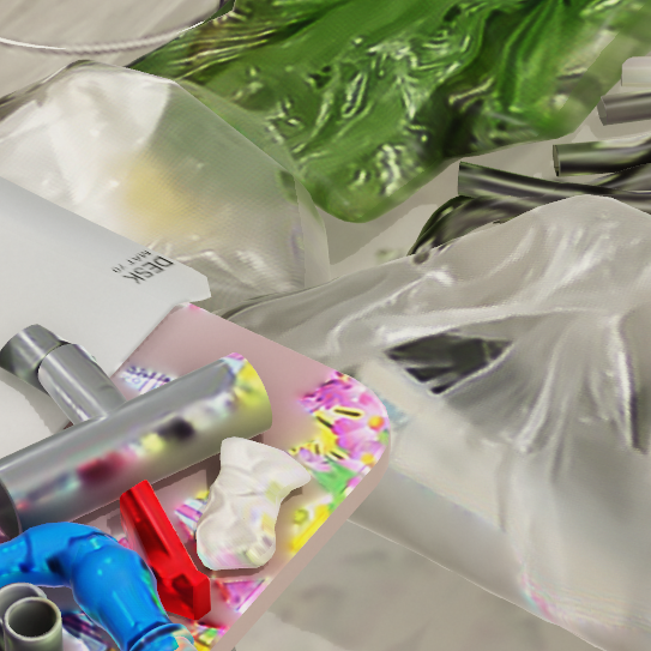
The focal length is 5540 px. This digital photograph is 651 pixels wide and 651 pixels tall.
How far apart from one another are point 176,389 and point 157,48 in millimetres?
576

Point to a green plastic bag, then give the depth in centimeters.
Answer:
[514,47], 260.9 centimeters

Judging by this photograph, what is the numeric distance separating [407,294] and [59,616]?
1.489 feet

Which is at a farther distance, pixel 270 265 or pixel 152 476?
pixel 270 265

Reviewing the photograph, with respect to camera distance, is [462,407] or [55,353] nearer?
[55,353]

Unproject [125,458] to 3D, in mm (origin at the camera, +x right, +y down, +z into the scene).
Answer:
(-75, 50, 2082)

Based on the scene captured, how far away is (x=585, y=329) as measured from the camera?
2.42 m

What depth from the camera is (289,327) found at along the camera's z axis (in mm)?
2404

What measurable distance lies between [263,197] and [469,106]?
0.401 feet

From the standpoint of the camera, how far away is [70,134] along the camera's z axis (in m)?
2.55

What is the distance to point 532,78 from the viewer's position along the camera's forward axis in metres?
2.60

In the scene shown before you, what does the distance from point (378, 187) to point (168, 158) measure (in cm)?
10.5

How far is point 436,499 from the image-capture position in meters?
2.36

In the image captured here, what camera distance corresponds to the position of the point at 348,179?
2.58 m

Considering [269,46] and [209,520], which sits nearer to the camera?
[209,520]

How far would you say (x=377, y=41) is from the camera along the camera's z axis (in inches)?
103.37

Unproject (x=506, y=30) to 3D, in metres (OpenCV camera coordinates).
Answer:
(0.085, -0.139, 2.614)

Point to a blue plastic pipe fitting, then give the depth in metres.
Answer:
(49, 558), 2.051 metres

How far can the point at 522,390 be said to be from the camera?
7.869 feet
